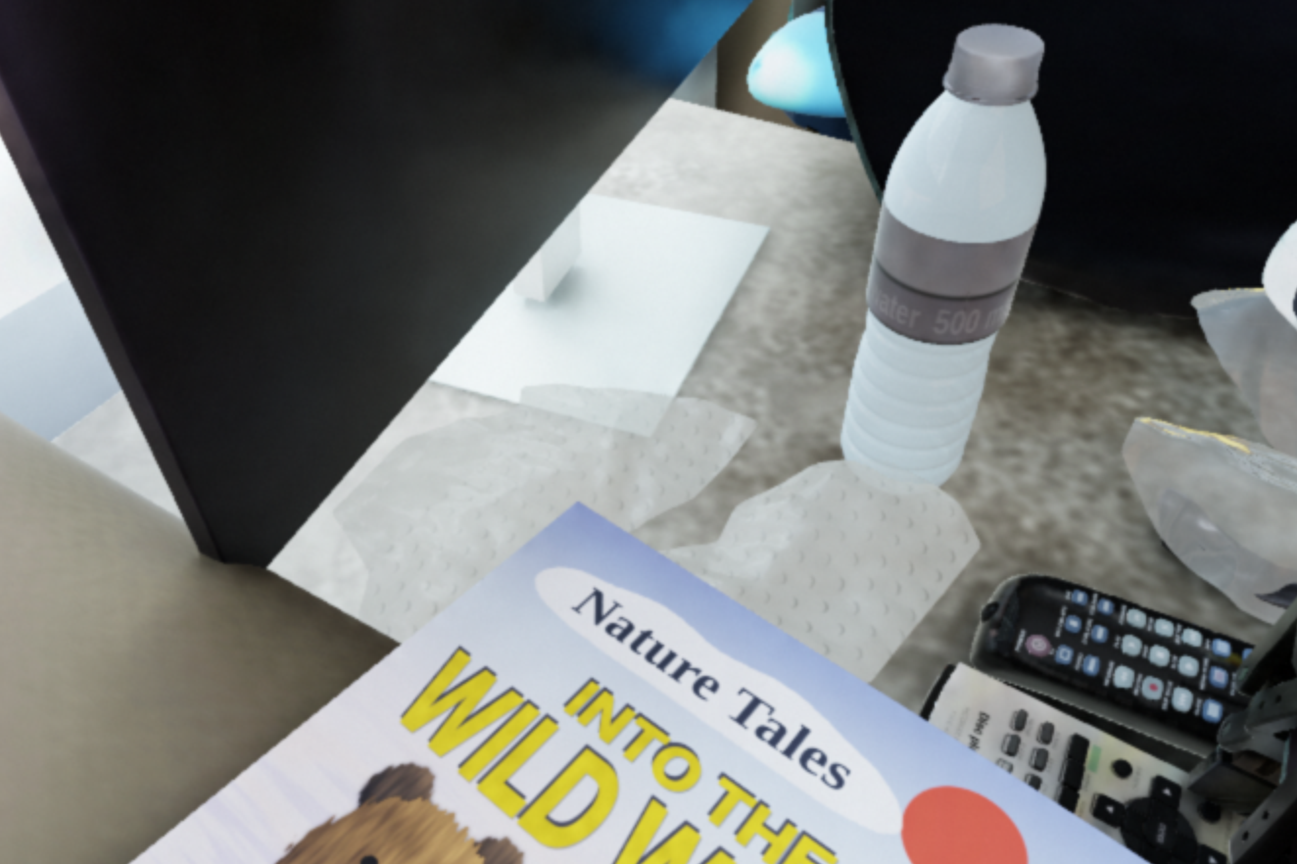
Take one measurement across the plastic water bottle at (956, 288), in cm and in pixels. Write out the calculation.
Physical size ≈ 5.3 cm
Endpoints: (869, 271), (1012, 300)
Size in the image = √((1012 − 869)² + (300 − 271)²) = 146 px
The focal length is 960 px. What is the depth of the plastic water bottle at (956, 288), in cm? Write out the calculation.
Depth = focal length × physical size / size in the image = 960 × 5.3 / 146 = 34.8 cm
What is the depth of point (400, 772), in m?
0.19
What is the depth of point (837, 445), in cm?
46.0
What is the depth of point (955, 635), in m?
0.39
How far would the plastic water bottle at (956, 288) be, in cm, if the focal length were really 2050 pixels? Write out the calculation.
Depth = focal length × physical size / size in the image = 2050 × 5.3 / 146 = 74.4 cm
